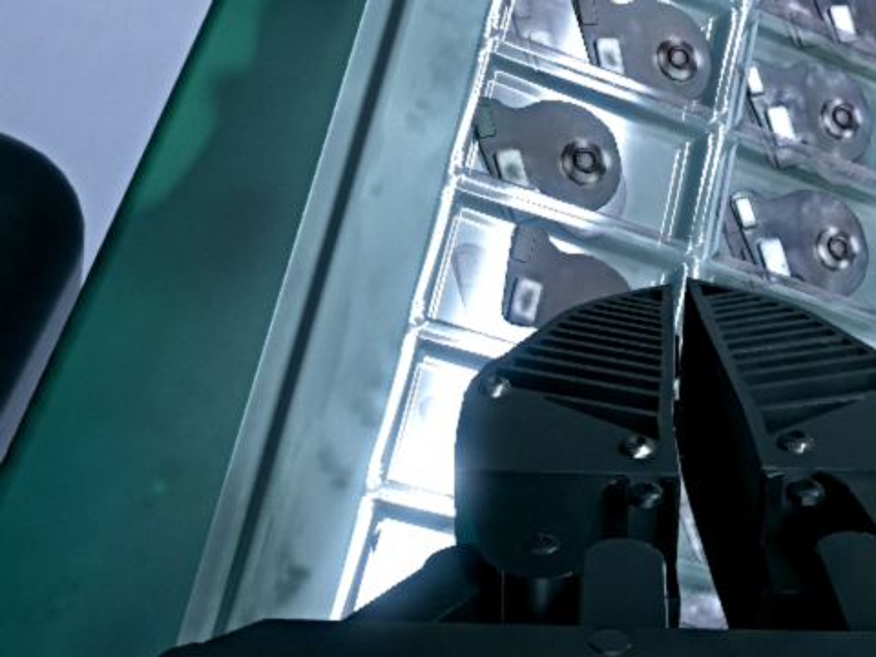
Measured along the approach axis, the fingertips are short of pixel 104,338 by 14 mm.
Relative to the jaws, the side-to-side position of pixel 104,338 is 87 mm left.
